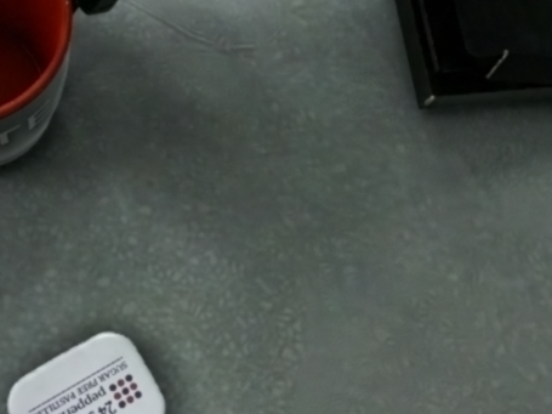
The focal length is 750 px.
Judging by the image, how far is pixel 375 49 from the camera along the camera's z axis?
1.327ft

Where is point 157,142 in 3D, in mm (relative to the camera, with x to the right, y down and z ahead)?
(-58, -31, 361)

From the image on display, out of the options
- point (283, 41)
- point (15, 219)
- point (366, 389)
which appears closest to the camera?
point (15, 219)

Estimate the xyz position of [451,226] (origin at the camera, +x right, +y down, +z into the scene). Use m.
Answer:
(0.089, 0.010, 0.391)

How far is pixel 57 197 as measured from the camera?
342 millimetres

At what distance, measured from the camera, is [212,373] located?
0.34 metres

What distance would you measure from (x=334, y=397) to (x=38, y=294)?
0.14m

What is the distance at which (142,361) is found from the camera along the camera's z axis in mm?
319

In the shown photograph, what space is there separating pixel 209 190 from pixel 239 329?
68 millimetres

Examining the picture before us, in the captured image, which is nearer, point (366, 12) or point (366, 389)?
point (366, 389)

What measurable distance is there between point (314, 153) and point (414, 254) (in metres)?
0.07

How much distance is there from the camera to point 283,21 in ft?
1.29

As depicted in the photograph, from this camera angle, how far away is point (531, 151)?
0.41 metres

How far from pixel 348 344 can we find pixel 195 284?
0.258ft

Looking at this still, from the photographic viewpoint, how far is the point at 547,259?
0.40m

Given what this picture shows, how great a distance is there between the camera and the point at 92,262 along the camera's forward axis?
1.111 feet

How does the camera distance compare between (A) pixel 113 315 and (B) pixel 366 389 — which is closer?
(A) pixel 113 315
